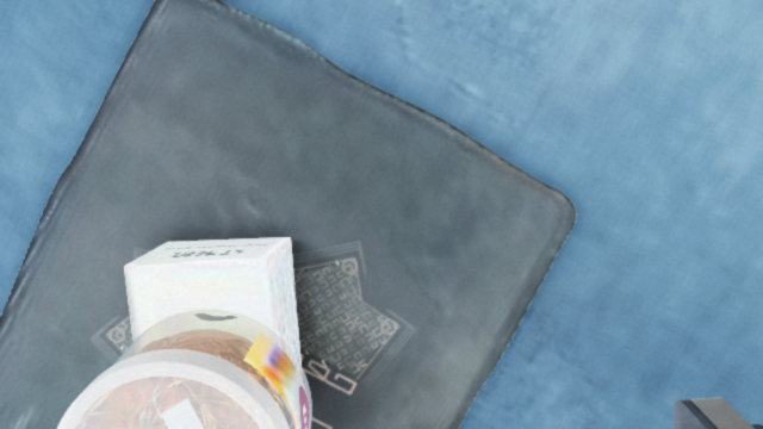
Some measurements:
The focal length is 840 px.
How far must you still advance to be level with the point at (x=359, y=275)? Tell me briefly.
Something like 252 mm.
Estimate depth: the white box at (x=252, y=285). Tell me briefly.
I'd say 341 mm.
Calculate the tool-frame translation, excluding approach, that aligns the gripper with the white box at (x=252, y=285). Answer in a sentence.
Move the gripper 63 mm to the left and 14 mm down.
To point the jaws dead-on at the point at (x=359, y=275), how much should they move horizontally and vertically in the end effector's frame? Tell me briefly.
Go 22 mm to the left and 23 mm down.
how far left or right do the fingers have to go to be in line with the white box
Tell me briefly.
That's 63 mm to the left.
